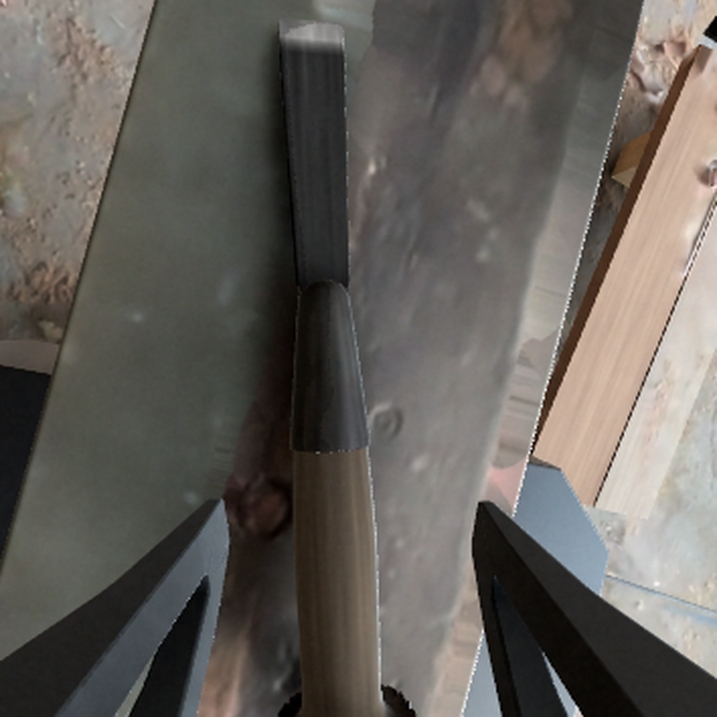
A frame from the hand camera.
**Question:** how far forward must the claw go to be level with the chisel near x=337, y=525
**Answer:** 2.7 centimeters

**Question:** how far forward must the claw go to be level with the point at x=272, y=622
**Answer:** 3.2 centimeters

**Question:** how far forward must the claw go to be level with the point at x=481, y=17
**Answer:** 13.9 centimeters

**Question:** What's the horizontal offset of the chisel near x=337, y=525 from the tool tip in this view?
**Answer:** 0.4 centimeters to the left

